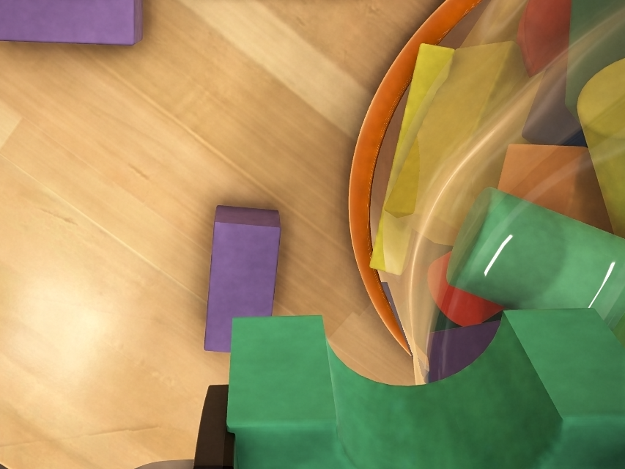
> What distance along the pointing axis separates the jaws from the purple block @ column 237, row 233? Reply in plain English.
The approach depth from the fingertips to the purple block @ column 237, row 233 is about 27.5cm.
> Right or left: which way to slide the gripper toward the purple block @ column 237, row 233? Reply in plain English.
The purple block @ column 237, row 233 is positioned to the gripper's left.
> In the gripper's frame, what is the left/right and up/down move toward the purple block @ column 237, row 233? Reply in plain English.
In the gripper's own frame, pointing the fingers straight at the purple block @ column 237, row 233 calls for a shift of 4.6cm left and 2.6cm down.
